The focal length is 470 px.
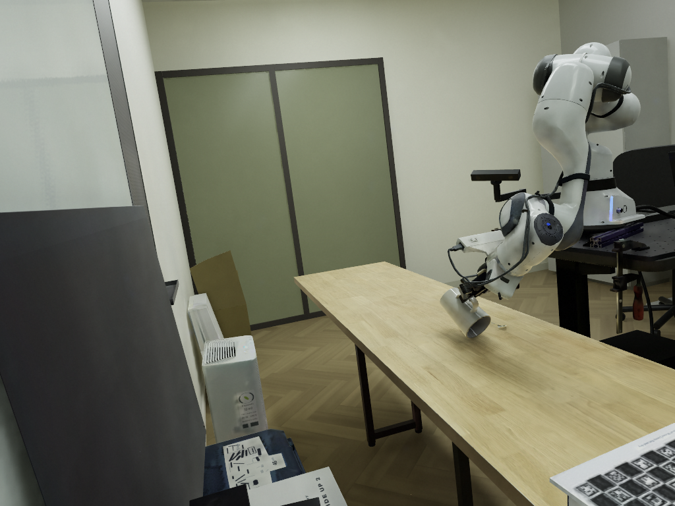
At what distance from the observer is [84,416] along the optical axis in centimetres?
46.5

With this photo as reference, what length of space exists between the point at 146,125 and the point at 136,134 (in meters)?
0.508

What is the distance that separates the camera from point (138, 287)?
2.856ft

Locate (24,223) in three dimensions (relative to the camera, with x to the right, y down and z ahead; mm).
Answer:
(-292, -28, 441)

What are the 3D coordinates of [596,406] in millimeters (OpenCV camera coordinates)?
(482, 285, 879)

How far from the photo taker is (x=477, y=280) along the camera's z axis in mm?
1158

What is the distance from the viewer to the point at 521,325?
4.422 ft

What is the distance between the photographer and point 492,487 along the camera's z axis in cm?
169.8

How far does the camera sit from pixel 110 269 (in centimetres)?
70.4

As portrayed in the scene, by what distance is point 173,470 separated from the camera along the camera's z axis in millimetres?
778

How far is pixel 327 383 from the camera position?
275.8 centimetres

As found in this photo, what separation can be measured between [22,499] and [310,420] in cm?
210.0

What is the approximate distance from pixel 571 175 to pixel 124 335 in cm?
98.3

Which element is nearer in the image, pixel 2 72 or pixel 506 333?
pixel 2 72

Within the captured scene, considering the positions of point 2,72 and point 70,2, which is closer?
point 2,72

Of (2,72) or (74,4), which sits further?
(74,4)

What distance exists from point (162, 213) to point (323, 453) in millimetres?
1293
